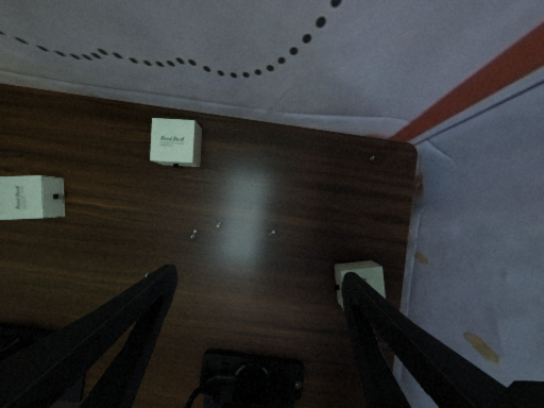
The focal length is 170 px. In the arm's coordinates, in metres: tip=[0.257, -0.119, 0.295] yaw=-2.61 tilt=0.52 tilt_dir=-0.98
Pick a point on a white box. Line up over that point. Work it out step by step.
White box: at (169, 136)
Where the gripper would land: (267, 223)
Offset right in the picture ≈ -0.188 m
Offset up in the picture ≈ 0.149 m
Picture right, in the arm's axes = (cos(yaw), sin(yaw)) = (cos(-2.61), sin(-2.61)) = (-0.862, -0.507)
Picture up, in the arm's axes = (-sin(yaw), cos(yaw)) = (0.507, -0.862)
Move = offset right · picture right + offset up · picture up = -0.188 · (-0.862, -0.507) + 0.149 · (0.507, -0.862) = (0.238, -0.033) m
New position = tip + move = (0.257, -0.119) + (0.238, -0.033) = (0.495, -0.152) m
Distance to move = √(0.238² + (-0.033)²) = 0.240 m
Already lined up (within 0.02 m)? 0.240 ≥ 0.02, so no
